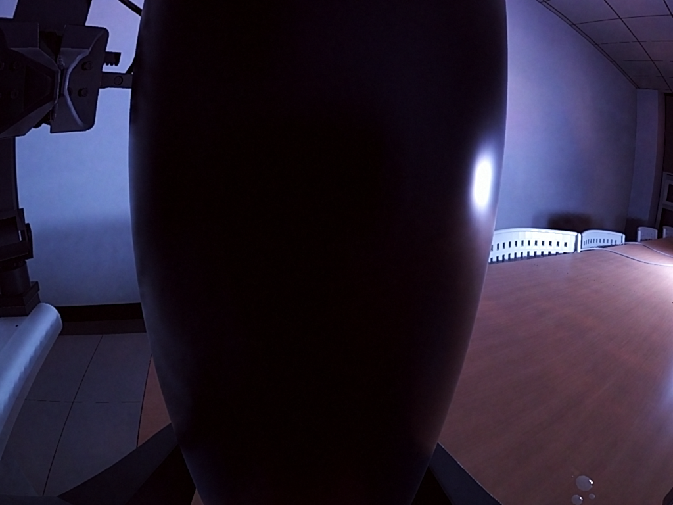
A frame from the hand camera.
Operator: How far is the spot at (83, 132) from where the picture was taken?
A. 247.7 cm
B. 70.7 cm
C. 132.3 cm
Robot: C.
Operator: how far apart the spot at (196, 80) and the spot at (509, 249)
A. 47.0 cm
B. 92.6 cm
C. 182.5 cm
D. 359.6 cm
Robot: B.
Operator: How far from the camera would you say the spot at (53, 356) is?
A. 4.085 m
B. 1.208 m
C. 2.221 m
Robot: B.
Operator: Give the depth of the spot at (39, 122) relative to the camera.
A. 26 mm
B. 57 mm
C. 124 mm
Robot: C.
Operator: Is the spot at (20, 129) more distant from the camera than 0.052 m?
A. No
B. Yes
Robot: B.
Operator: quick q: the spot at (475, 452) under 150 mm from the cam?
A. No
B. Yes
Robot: A.
